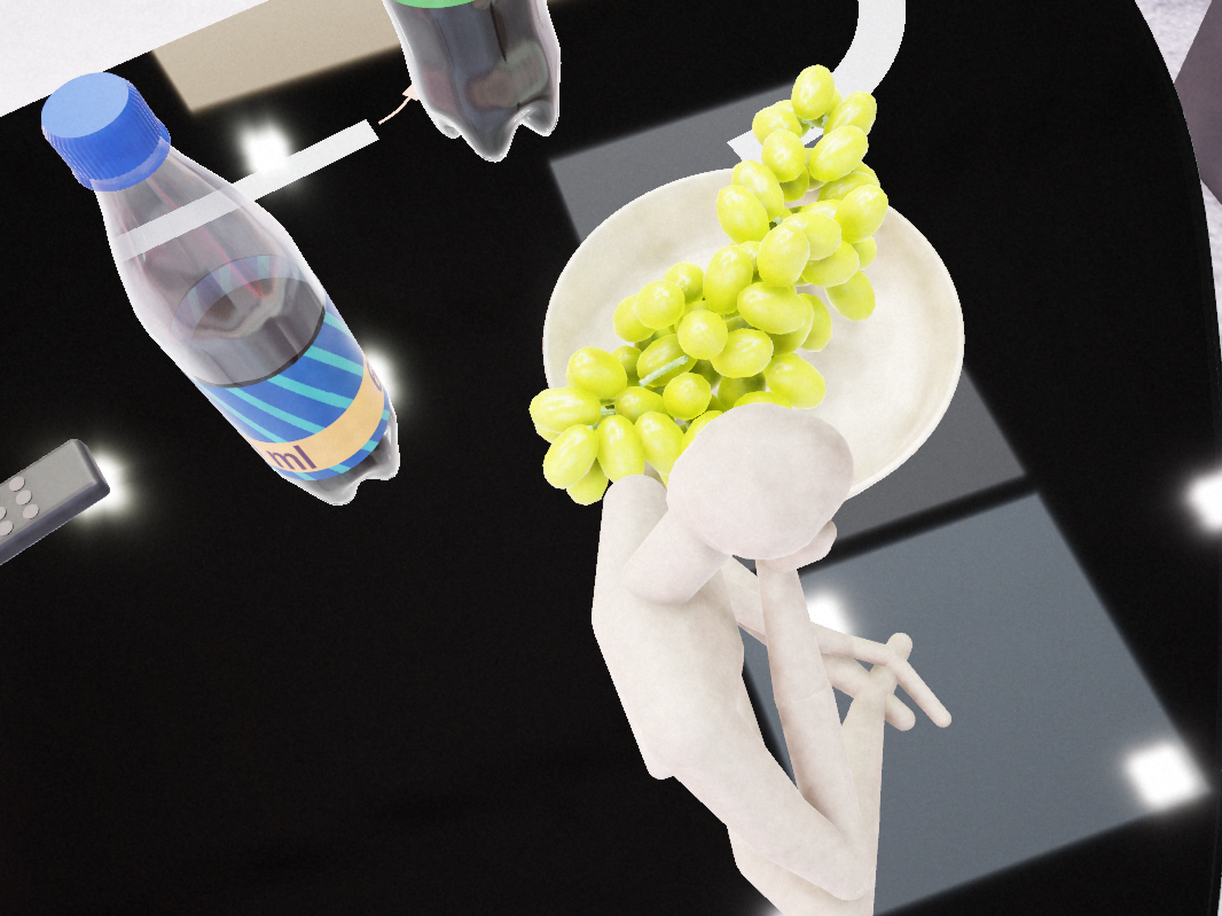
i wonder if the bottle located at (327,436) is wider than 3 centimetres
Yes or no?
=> Yes
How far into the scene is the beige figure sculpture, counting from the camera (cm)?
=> About 27.1 centimetres
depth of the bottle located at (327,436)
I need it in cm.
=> About 43.8 centimetres
